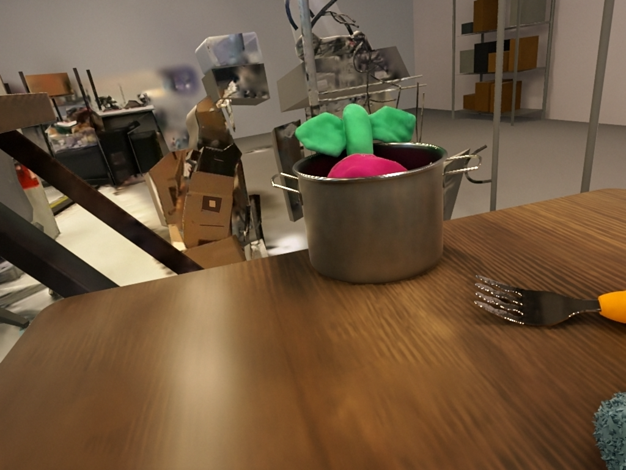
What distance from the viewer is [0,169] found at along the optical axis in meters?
1.480

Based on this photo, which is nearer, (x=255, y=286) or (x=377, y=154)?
(x=255, y=286)

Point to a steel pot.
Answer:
[364,227]

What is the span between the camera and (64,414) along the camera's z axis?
0.573ft

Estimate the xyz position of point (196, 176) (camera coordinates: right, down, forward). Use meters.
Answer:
(-0.498, -0.249, 1.761)

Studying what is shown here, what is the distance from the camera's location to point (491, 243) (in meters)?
0.275

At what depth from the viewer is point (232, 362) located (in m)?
0.193

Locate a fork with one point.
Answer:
(530, 310)

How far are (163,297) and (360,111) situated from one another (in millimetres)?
182

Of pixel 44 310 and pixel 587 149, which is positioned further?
pixel 587 149

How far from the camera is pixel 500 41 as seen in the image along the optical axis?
164.0cm

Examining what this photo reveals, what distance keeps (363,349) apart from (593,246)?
0.169 metres

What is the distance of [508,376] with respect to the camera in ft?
0.537

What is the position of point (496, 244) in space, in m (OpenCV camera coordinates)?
(0.121, 0.006, 0.273)

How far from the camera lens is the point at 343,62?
1113 mm

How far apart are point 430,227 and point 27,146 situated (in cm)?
24.2

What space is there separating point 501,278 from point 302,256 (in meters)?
0.129

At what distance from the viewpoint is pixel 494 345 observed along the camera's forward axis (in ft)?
0.596
